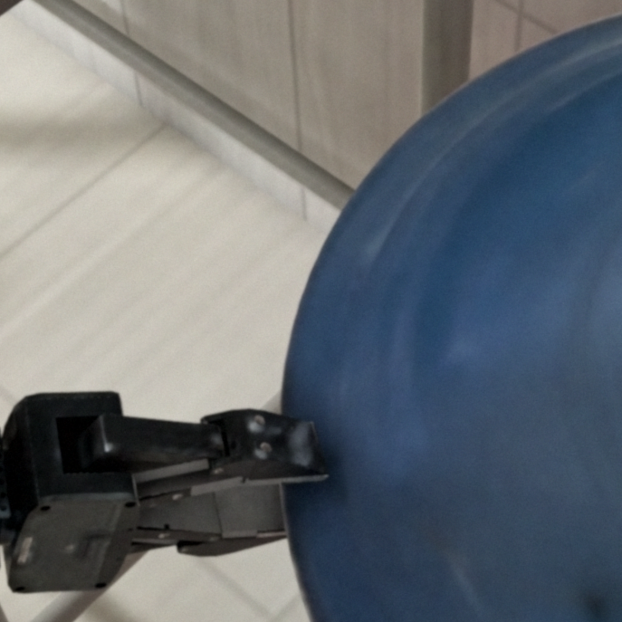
distance camera to the point at (502, 233)	75 centimeters
camera-to-point at (405, 370) distance	72 centimeters
the point at (301, 215) depth (from camera)	170 centimeters
the point at (502, 233) ↔ the point at (315, 18) distance	72 centimeters
farther object (the point at (315, 18) | the point at (397, 498))	the point at (315, 18)
range to the point at (436, 38)	116 centimeters
